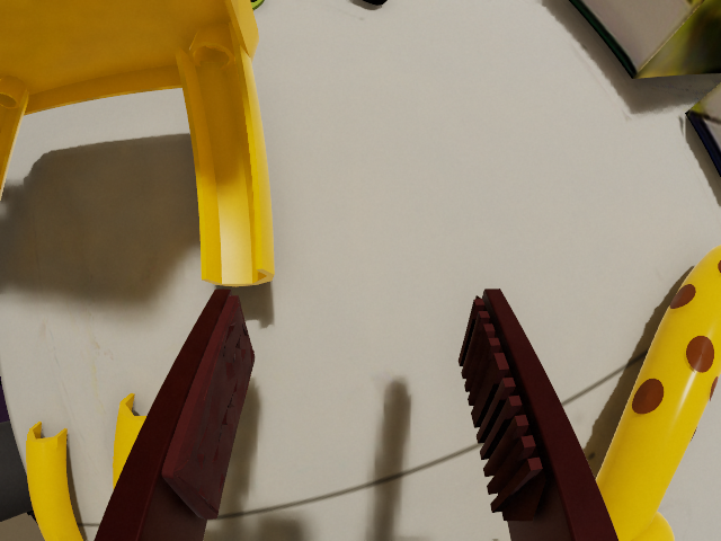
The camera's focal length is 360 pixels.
The spot at (x=691, y=325): how much farther than the spot at (x=158, y=520)?
Roughly 2.8 inches
Distance between the spot at (x=127, y=418) and the yellow leg @ (x=239, y=191) please
Roughly 4.1 inches
Depth of the yellow leg @ (x=239, y=191) from the viewer?
Roughly 4.8 inches
From where the camera stands, is the spot at (x=233, y=259) or the spot at (x=215, y=395) closer?
The spot at (x=215, y=395)
Find the depth of the spot at (x=677, y=423).
Roughly 3.7 inches
How far into the scene is the spot at (x=70, y=27), counting from the camera?
Roughly 3.3 inches
distance from camera to the spot at (x=127, y=418)?
Roughly 4.6 inches
